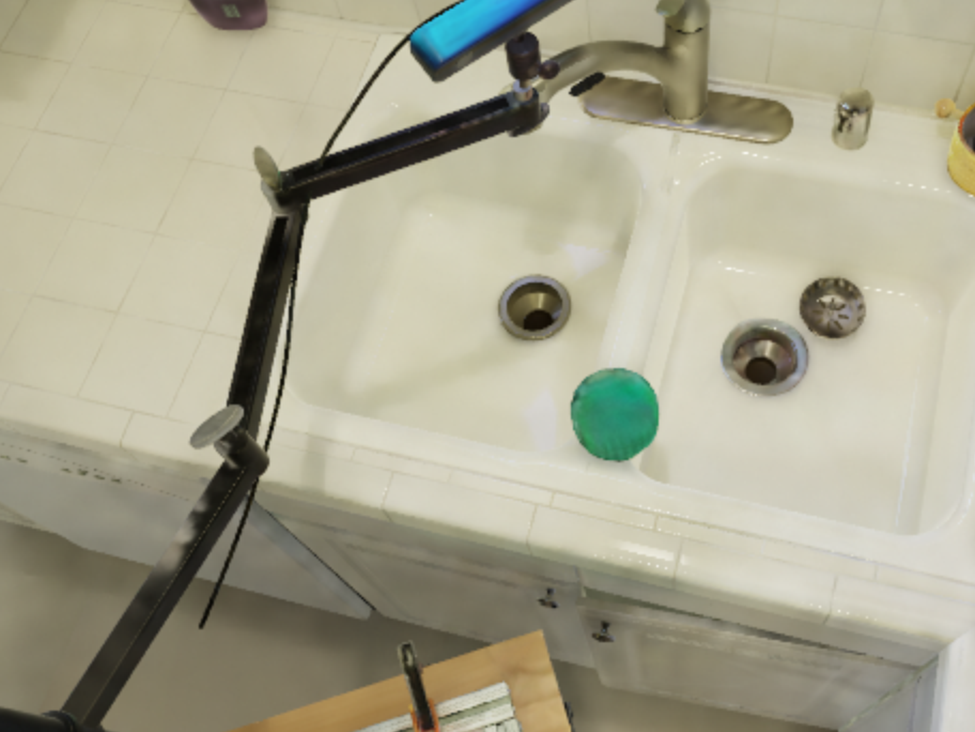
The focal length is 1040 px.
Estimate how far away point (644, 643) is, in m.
1.382
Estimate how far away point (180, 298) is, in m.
1.215
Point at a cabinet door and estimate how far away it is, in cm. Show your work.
Location: (781, 671)
Edge pixels: (586, 639), (884, 695)
Span in pixels = sqrt((884 - 586)**2 + (695 - 639)**2) = 303 px
Real span ~ 40.8 cm
Distance = focal length * real span / span in pixels = 1040 * 40.8 / 303 = 140.0 cm
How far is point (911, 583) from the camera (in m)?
1.030
